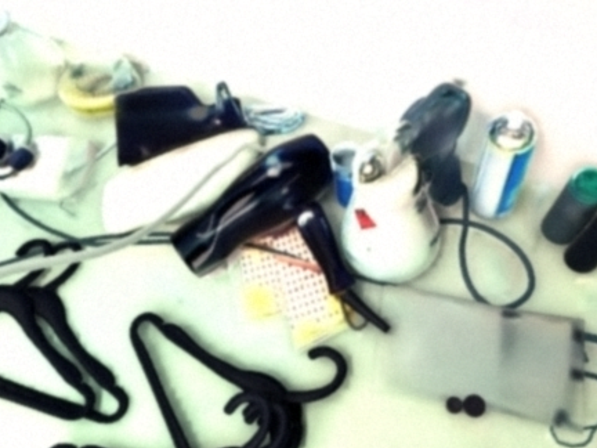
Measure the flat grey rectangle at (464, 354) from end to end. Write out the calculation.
True size ≈ 22.0 cm
Opposite edges: (377, 338), (584, 376)
Size in pixels = √((584 - 377)² + (376 - 338)²) = 210 px
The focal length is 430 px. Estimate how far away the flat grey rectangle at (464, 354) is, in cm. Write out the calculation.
Distance = focal length · true size / size in pixels = 430 · 22.0 / 210 = 45.0 cm
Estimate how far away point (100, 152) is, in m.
0.636
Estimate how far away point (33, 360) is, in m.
0.516
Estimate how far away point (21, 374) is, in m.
0.510
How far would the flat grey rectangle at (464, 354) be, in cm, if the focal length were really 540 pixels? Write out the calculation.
Distance = focal length · true size / size in pixels = 540 · 22.0 / 210 = 56.6 cm
